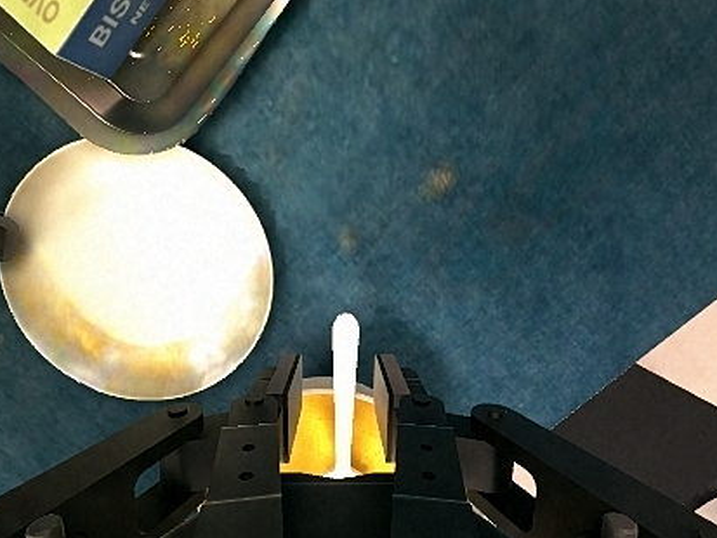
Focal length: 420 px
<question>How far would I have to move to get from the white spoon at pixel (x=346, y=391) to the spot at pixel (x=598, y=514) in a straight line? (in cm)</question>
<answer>Around 11.8 cm, point to point.</answer>
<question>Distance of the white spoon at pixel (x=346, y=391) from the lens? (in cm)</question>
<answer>Roughly 18.2 cm.</answer>
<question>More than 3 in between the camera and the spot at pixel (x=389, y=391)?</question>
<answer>Yes</answer>
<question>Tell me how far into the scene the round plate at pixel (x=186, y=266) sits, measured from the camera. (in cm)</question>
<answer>Maybe 22.6 cm.</answer>
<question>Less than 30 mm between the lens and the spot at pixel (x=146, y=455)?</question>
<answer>No</answer>
